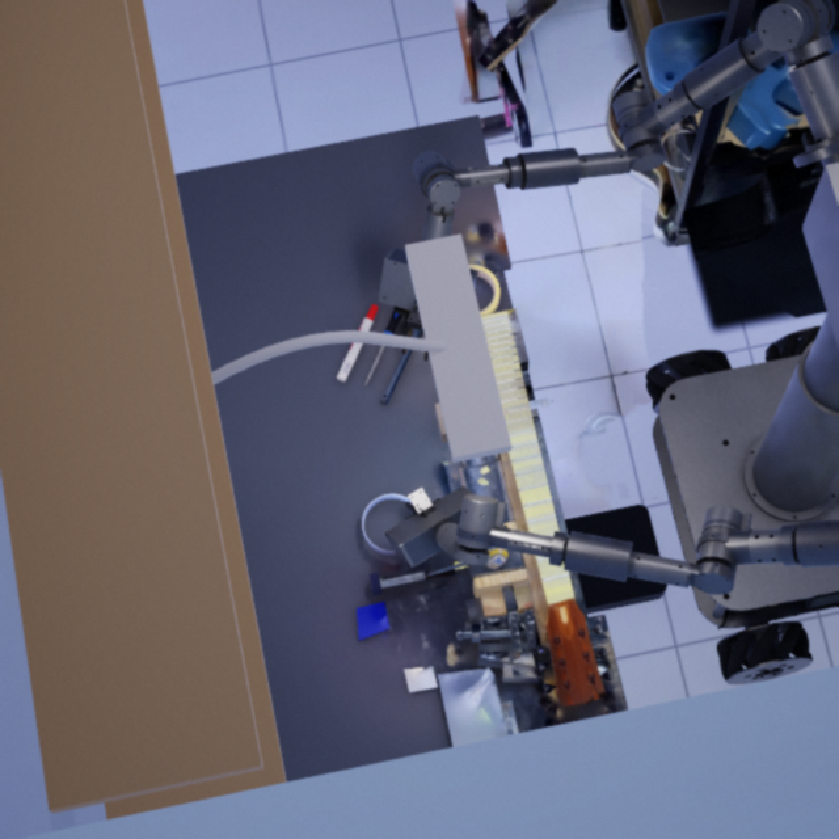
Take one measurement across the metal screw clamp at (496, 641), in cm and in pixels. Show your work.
Real size: about 8.1 cm
Endpoints: (495, 616), (497, 667)
Apparent size = sqrt((497 - 495)^2 + (667 - 616)^2) = 51 px
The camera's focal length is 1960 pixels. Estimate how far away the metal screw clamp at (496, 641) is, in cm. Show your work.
Depth = focal length * real size / apparent size = 1960 * 8.1 / 51 = 311.3 cm
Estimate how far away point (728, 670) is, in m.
3.879
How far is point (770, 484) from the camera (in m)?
3.738
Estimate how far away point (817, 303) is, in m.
4.226
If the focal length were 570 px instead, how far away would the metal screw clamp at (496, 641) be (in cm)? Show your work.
Depth = focal length * real size / apparent size = 570 * 8.1 / 51 = 90.5 cm
